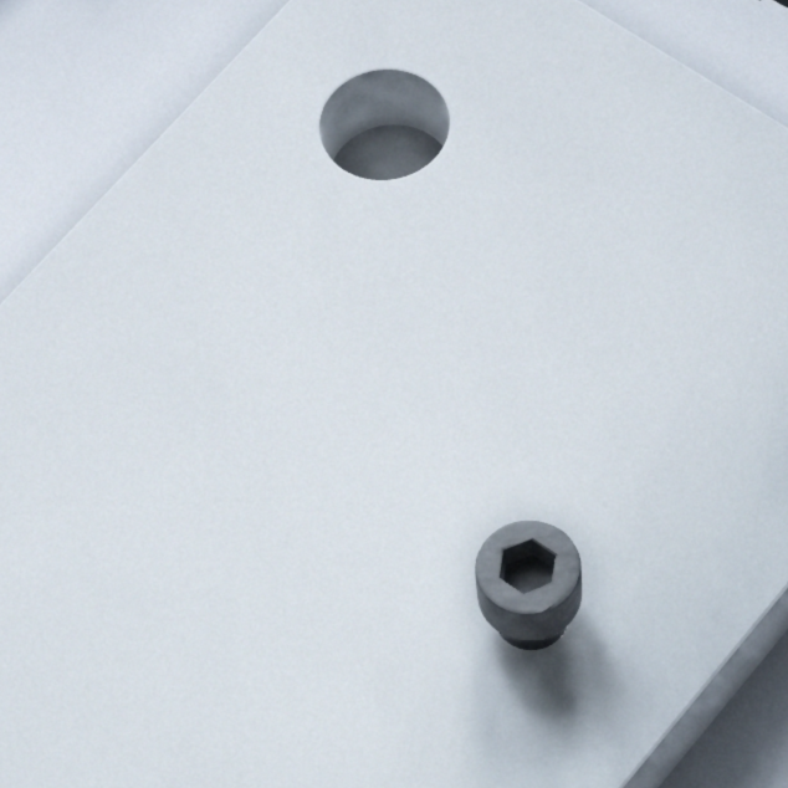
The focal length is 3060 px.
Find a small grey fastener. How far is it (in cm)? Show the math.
Location: (526, 608)
Edge pixels: (476, 585), (581, 585)
Apparent size = 581 - 476 = 105 px
True size ≈ 1.2 cm
Depth = focal length · true size / apparent size = 3060 · 1.2 / 105 = 35.0 cm
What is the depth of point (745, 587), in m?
0.367
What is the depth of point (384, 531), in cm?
37.5
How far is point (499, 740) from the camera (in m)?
0.362
